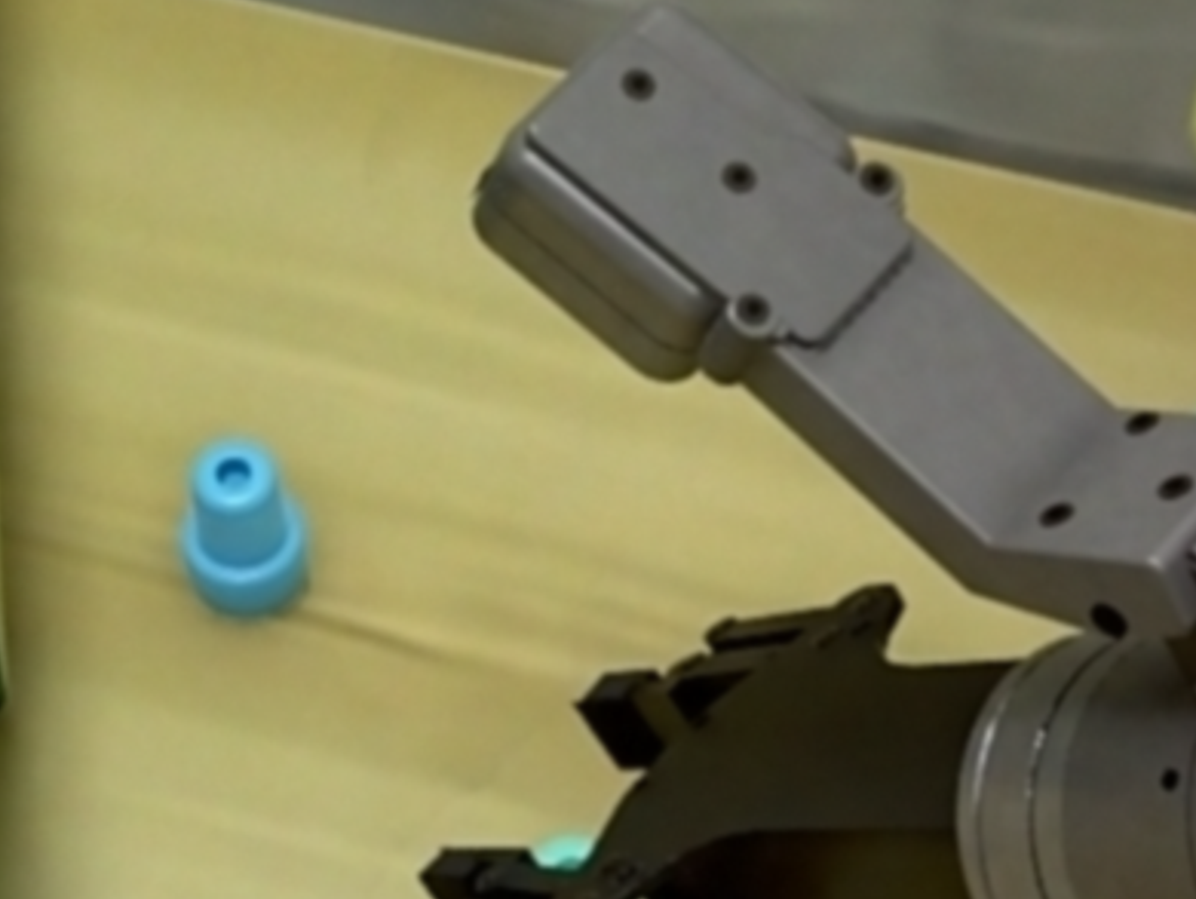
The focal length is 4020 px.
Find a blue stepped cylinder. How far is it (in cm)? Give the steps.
Location: (228, 513)
Endpoints: (181, 529), (305, 529)
Size in the image = 305 - 181 = 124 px
Real size ≈ 2.7 cm
Depth = focal length × real size / size in the image = 4020 × 2.7 / 124 = 87.5 cm
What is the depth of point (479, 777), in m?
0.837
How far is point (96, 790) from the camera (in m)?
0.845
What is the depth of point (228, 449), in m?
0.840
